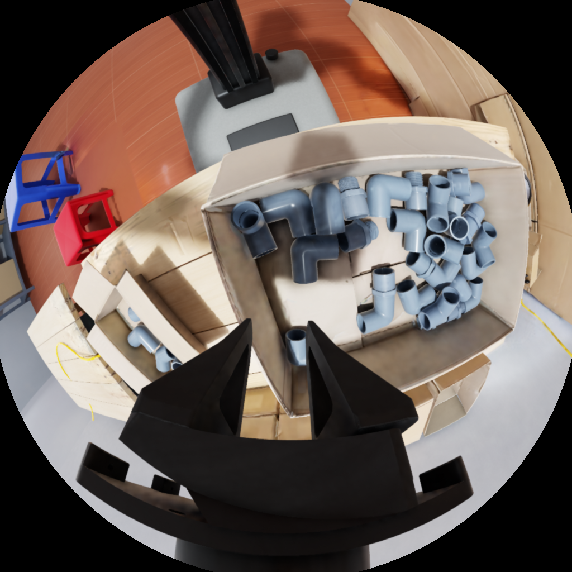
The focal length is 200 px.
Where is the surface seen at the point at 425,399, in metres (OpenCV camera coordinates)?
(0.174, 0.141, 0.184)

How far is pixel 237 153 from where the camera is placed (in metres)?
0.166

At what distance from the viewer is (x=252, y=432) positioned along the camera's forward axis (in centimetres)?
23.3

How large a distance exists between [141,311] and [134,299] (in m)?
0.017

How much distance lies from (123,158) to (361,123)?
109.3 centimetres

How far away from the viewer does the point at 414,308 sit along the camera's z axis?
0.692 ft

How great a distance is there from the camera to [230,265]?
0.148 metres

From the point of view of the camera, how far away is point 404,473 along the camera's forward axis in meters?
0.025

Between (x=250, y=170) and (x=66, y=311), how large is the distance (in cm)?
53.9

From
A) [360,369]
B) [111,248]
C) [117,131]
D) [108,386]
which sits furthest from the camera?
[117,131]

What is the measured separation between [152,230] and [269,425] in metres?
0.307

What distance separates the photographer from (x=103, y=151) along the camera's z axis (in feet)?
1.948

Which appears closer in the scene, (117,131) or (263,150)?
(263,150)

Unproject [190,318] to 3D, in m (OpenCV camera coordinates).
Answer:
(-0.135, 0.046, 0.265)

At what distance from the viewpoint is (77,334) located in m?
0.302

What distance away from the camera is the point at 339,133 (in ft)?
0.485
